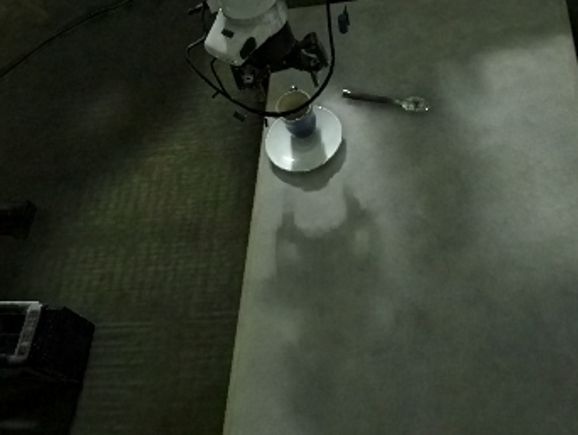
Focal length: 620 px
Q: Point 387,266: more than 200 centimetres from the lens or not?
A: no
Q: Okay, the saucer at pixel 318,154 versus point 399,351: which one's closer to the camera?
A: Point 399,351 is closest.
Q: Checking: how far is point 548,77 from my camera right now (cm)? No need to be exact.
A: Estimated at 104 centimetres.
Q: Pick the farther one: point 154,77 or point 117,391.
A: Point 154,77 sits farther back.
